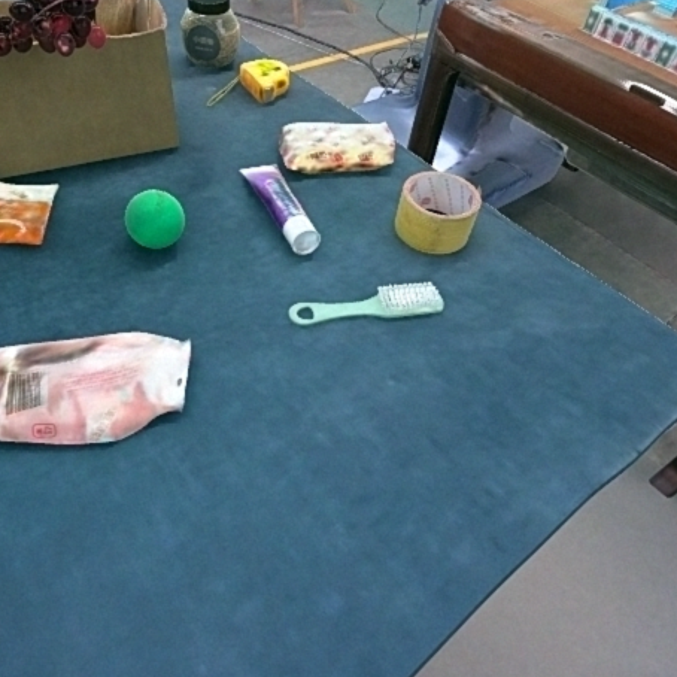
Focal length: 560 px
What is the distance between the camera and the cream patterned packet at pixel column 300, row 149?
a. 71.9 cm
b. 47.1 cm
a
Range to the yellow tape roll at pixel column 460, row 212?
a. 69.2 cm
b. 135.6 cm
a
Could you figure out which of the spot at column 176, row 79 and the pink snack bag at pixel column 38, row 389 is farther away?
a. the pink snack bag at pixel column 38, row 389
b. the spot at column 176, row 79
b
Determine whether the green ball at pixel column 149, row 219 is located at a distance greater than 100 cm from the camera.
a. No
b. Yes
a
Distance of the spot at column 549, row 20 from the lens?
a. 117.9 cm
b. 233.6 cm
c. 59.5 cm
a
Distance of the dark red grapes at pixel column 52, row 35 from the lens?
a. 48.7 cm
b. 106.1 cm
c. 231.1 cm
a
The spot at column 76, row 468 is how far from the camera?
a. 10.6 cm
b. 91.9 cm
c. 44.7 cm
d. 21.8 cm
c
